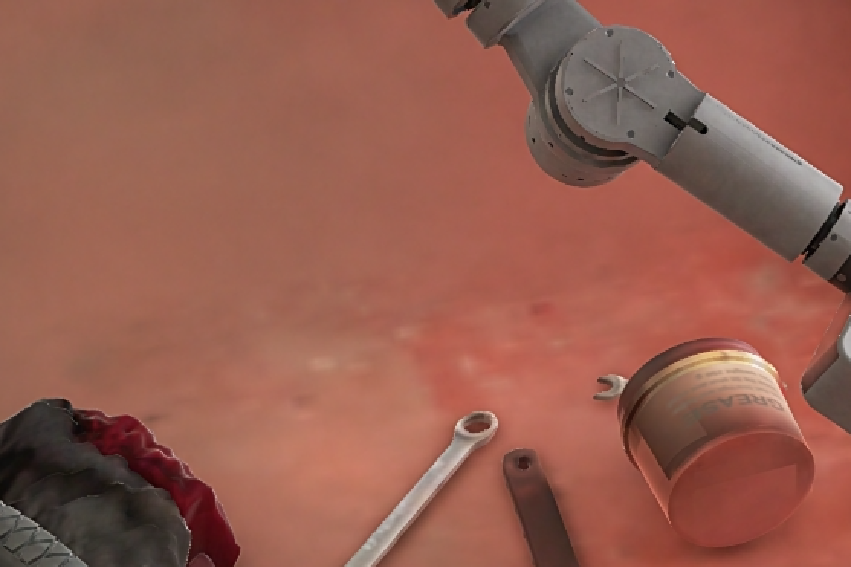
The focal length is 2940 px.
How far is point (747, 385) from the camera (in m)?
1.722
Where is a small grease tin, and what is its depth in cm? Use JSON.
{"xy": [747, 439], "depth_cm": 169.4}
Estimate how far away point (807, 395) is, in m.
1.500
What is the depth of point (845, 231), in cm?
151.6
